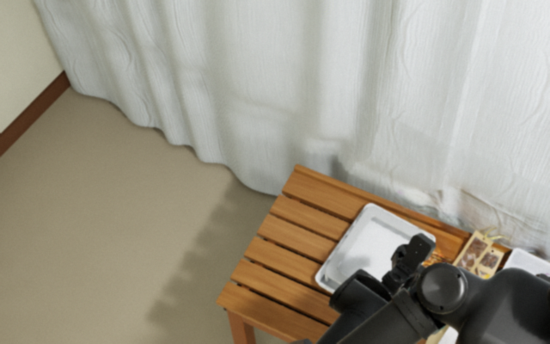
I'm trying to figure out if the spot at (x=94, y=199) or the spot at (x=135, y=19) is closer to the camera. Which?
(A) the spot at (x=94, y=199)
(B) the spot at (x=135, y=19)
(B) the spot at (x=135, y=19)

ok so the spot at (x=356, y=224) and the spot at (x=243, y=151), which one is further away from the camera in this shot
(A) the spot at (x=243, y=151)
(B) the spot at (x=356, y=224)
(A) the spot at (x=243, y=151)

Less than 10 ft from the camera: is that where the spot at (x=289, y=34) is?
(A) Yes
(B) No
(A) Yes

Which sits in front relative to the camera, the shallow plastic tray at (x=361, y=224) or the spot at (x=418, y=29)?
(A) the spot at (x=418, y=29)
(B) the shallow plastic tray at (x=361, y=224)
(A) the spot at (x=418, y=29)

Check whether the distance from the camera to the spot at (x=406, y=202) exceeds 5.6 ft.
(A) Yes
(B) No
(A) Yes

